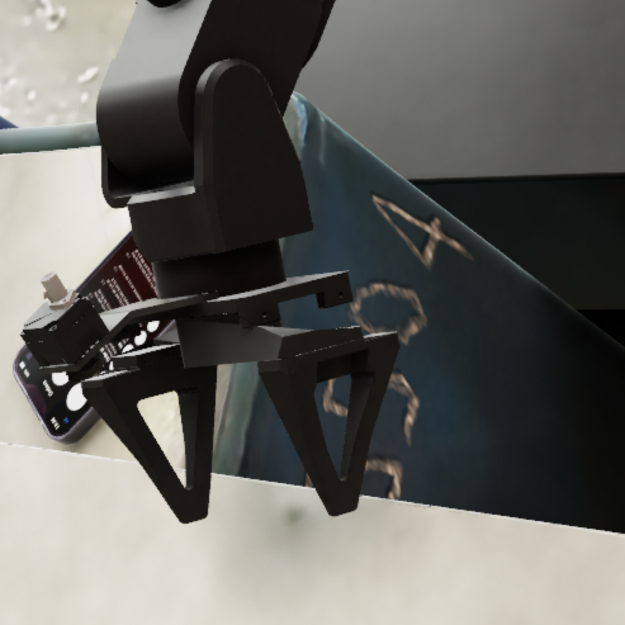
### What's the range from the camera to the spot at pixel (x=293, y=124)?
about 7.1 ft

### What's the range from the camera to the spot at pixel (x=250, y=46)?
about 5.9 ft

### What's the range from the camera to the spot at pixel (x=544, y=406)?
about 7.6 ft

